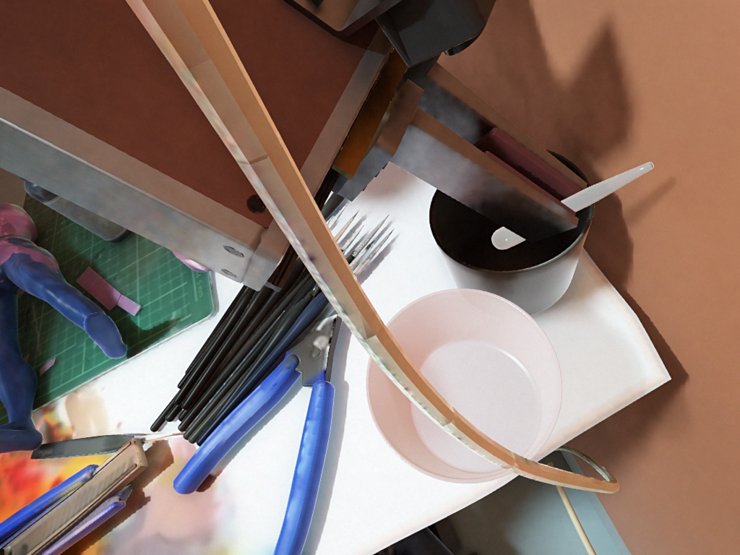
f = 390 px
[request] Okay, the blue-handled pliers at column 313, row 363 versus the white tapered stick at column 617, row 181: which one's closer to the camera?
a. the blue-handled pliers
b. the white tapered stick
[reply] b.
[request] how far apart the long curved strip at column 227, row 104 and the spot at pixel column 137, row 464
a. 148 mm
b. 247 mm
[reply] b.
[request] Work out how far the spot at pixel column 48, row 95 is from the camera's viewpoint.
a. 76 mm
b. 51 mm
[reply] a.
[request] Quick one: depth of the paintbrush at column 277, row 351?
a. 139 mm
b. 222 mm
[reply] b.
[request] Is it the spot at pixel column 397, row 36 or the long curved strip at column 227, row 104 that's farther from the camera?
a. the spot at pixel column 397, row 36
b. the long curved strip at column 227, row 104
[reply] a.
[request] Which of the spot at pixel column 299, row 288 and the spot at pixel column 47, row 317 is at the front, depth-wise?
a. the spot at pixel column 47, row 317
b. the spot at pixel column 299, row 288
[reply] b.
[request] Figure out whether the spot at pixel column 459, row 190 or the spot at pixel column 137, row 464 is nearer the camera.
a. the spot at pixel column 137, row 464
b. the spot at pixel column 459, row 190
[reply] b.
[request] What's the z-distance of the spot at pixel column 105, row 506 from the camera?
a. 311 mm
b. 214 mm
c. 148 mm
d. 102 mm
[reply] b.
